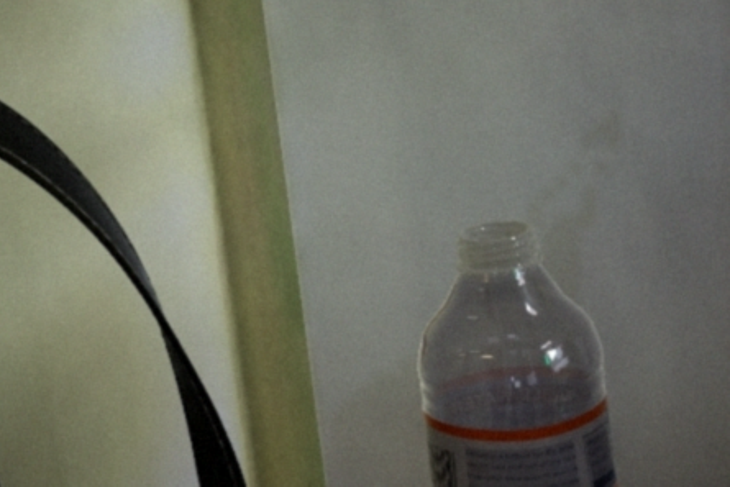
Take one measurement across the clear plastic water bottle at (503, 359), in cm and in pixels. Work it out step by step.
True span ~ 6.2 cm
Opposite edges: (418, 369), (601, 348)
Apparent span = sqrt((601 - 418)**2 + (369 - 348)**2) = 184 px
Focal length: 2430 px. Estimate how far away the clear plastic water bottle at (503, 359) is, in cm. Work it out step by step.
Depth = focal length * true span / apparent span = 2430 * 6.2 / 184 = 81.9 cm
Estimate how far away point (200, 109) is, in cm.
142.9
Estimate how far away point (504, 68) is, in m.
1.317
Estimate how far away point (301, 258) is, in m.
1.410
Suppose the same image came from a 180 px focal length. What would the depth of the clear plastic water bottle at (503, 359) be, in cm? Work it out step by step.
Depth = focal length * true span / apparent span = 180 * 6.2 / 184 = 6.1 cm
